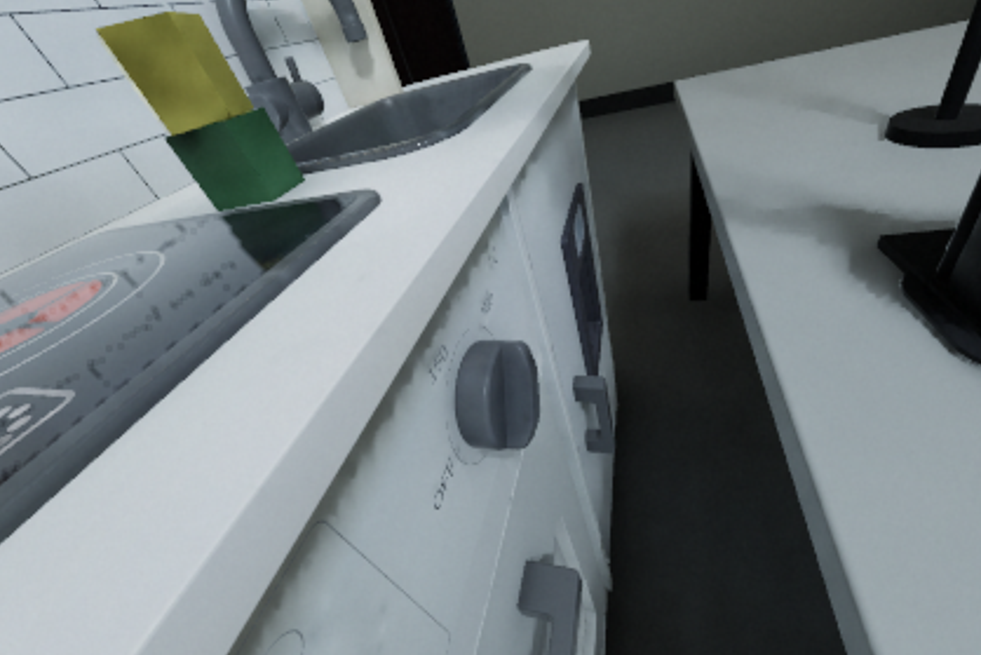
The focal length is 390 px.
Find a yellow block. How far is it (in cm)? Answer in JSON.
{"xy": [163, 80], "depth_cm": 16.3}
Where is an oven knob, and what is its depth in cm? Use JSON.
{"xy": [491, 381], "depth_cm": 13.0}
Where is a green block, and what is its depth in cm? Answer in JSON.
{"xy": [245, 151], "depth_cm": 18.0}
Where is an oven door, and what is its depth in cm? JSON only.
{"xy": [543, 646], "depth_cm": 25.1}
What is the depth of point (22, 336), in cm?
11.8
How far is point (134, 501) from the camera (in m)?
0.06
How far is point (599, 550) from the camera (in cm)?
39.6
